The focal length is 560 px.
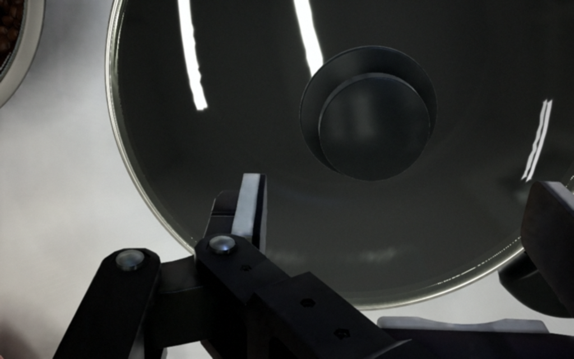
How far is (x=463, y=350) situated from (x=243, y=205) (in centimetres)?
6.4

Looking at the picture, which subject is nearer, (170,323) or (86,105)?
(170,323)

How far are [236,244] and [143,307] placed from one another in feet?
0.084

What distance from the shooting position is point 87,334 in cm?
9.3

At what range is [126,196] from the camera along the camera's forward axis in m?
0.415

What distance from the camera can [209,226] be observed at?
0.445 ft

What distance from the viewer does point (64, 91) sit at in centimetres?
38.2

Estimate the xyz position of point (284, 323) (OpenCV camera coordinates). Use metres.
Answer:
(0.000, 0.023, 0.089)

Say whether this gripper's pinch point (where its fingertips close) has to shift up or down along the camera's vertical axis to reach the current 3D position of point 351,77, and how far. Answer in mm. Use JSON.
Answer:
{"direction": "up", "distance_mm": 47}

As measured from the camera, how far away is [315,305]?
3.66 inches

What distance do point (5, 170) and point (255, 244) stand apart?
1.130 ft

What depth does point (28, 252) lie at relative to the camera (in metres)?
0.436

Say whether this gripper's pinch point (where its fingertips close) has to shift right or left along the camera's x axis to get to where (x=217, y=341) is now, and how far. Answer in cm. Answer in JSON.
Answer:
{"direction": "left", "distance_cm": 4.7}

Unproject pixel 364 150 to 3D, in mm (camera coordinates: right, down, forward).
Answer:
(32, -12, 226)

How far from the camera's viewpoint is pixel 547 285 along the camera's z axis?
0.315 metres

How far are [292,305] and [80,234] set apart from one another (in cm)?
37.3

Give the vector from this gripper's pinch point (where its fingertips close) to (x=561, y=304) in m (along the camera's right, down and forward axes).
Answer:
(0.126, 0.068, 0.147)

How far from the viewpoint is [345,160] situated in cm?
23.1

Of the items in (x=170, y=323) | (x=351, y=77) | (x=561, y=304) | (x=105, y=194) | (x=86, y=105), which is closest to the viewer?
(x=170, y=323)

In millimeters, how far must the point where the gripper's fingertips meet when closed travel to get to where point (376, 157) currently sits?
57

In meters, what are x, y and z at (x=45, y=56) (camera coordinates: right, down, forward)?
(-0.162, -0.082, 0.372)

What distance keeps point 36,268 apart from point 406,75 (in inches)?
13.54

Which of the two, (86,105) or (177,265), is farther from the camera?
(86,105)

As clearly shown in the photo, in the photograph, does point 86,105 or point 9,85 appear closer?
point 9,85

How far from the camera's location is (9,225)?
1.397ft

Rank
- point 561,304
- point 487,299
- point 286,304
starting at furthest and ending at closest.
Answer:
1. point 487,299
2. point 561,304
3. point 286,304

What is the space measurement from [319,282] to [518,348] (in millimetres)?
36
